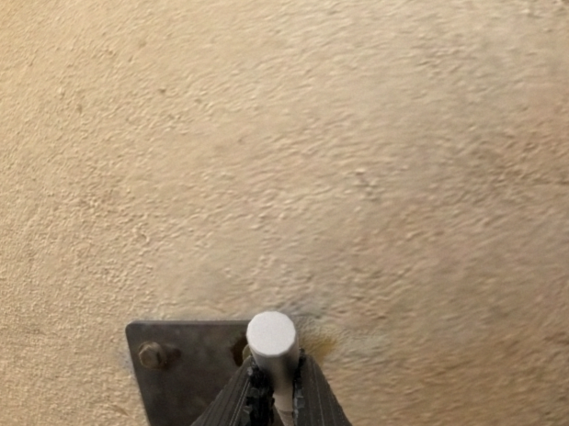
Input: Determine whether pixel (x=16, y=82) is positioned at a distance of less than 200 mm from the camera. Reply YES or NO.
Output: NO
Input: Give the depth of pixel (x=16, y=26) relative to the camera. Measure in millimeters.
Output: 252 mm
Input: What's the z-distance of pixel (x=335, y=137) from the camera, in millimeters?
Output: 246 mm
